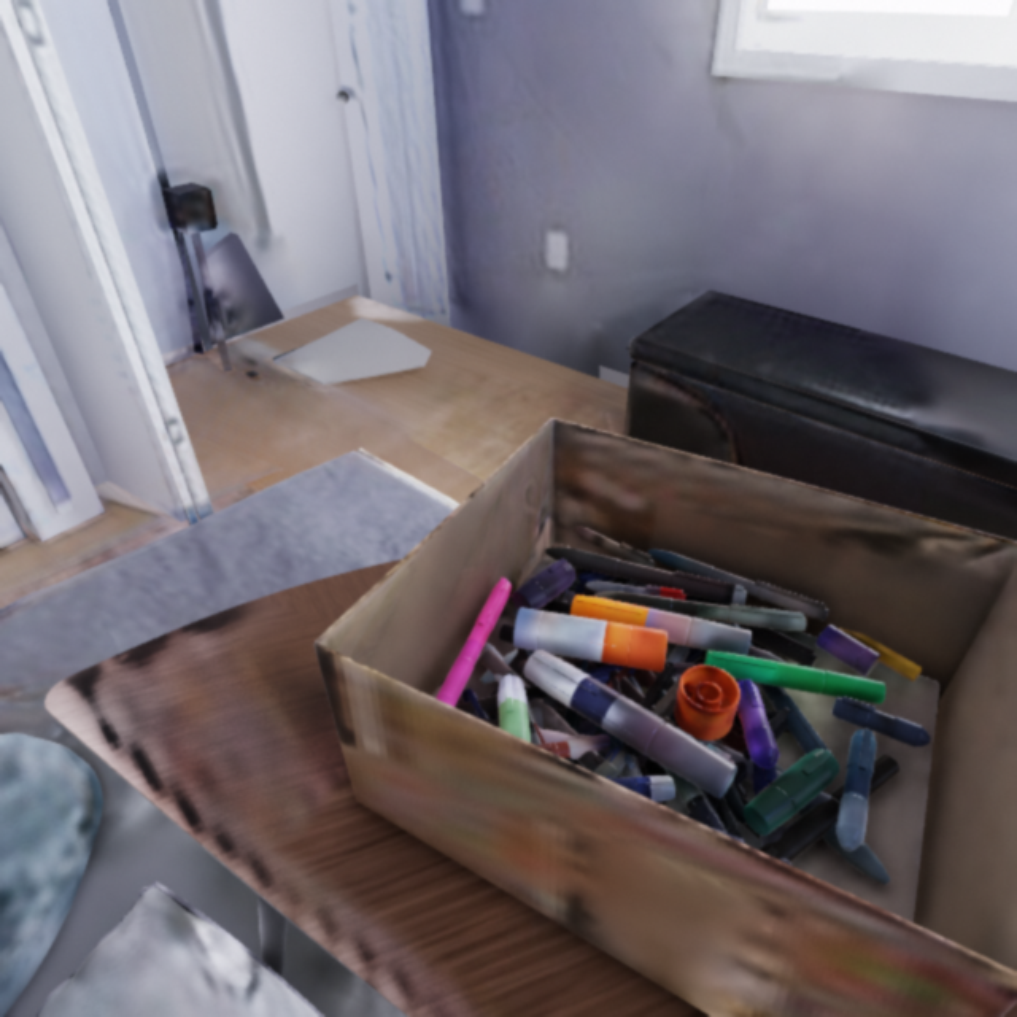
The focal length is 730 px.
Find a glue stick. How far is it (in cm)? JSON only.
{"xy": [610, 641], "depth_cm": 34.2}
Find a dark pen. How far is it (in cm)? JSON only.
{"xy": [583, 558], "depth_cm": 40.2}
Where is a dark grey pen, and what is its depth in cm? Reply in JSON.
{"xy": [668, 558], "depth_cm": 40.5}
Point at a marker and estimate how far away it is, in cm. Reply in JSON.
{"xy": [579, 685], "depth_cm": 32.2}
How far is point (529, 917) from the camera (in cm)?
29.6
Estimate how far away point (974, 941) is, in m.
0.220
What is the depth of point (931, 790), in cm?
32.5
